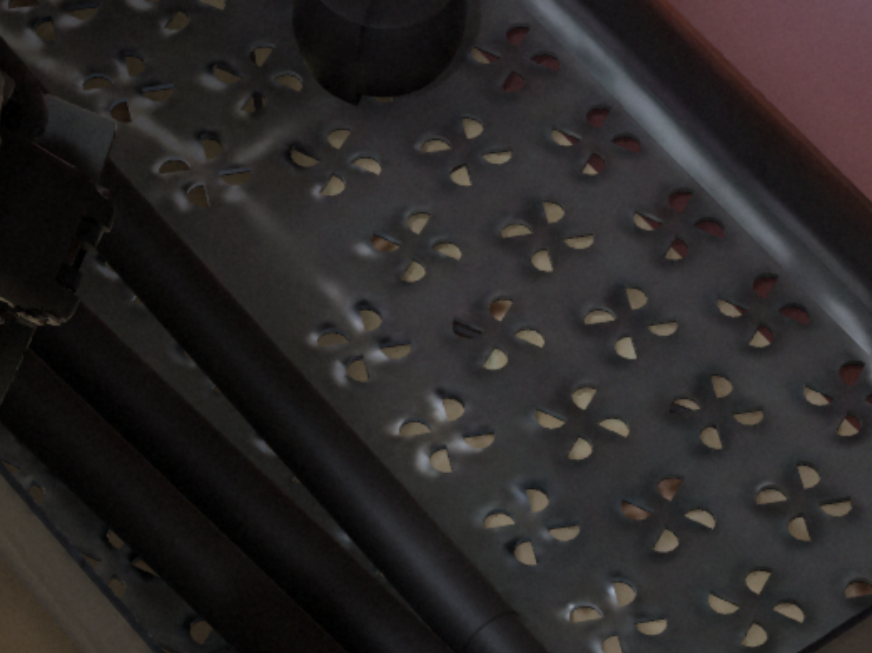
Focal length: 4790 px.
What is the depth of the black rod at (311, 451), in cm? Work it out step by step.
True span ≈ 1.4 cm
Edges: (290, 470), (345, 421)
Span in the image = sqrt((345 - 290)^2 + (470 - 421)^2) = 74 px
Depth = focal length * true span / span in the image = 4790 * 1.4 / 74 = 90.6 cm
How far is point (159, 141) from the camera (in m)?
0.935
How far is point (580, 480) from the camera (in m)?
0.893
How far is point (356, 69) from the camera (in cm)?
93.0
